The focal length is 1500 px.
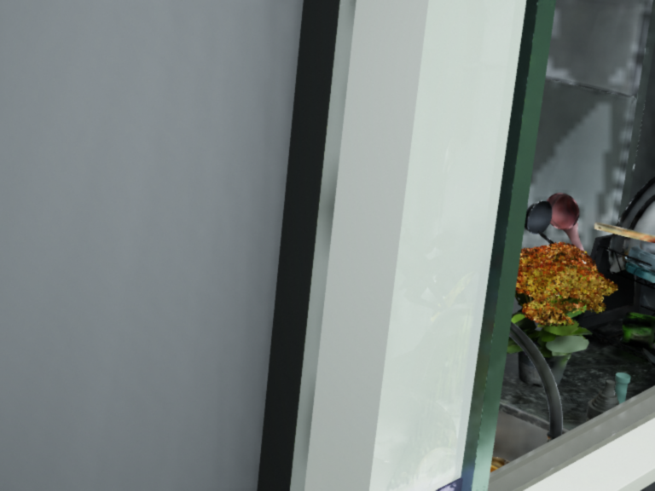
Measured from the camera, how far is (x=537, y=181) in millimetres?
3497

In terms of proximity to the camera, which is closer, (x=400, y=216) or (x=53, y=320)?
(x=53, y=320)

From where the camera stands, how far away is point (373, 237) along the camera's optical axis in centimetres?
150.5

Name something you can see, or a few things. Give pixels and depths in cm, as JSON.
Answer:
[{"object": "light wooden utensil", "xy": [624, 231], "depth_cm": 291.5}, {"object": "black ladle", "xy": [541, 208], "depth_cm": 307.8}]

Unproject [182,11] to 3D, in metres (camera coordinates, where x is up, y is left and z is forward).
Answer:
(0.210, 0.131, 1.352)

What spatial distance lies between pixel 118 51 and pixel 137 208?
0.503 feet

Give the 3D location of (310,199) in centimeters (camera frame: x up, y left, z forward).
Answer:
(4.7, 1.7, 151.6)

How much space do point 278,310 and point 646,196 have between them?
154.1cm

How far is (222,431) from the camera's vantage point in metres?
1.570

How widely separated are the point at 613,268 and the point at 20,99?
1971 millimetres

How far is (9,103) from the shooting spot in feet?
4.038

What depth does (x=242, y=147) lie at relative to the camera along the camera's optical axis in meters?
1.467

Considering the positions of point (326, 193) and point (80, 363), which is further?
point (326, 193)

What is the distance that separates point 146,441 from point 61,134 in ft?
1.159

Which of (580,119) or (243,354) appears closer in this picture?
(243,354)

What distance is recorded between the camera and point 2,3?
1196 mm

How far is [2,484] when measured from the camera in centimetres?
134.7

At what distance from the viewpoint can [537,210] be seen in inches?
121.27
